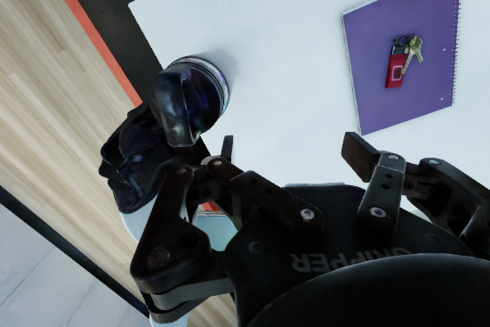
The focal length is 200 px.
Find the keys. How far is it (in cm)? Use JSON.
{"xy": [415, 44], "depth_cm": 38.6}
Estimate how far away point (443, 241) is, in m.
0.067
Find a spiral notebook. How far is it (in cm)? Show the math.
Position in the image: (393, 13)
Edges: (347, 59), (456, 42)
Size in pixels = √((456 − 347)² + (59 − 42)²) = 110 px
Actual size ≈ 21.2 cm
Distance from the camera = focal length × actual size / size in pixels = 200 × 21.2 / 110 = 38.5 cm
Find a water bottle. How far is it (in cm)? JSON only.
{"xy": [220, 74], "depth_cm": 23.3}
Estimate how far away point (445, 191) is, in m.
0.104
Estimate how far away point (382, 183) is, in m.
0.086
